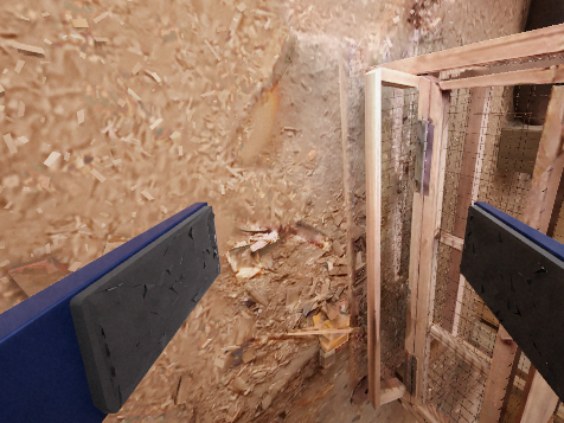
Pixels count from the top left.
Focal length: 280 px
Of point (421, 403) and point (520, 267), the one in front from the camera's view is point (520, 267).
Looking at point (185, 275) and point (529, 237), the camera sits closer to point (529, 237).
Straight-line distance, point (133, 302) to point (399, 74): 0.39 metres.
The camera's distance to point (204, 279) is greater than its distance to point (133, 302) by 0.03 metres.
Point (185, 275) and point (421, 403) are 0.64 metres apart.
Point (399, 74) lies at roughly 0.34 metres from the camera.
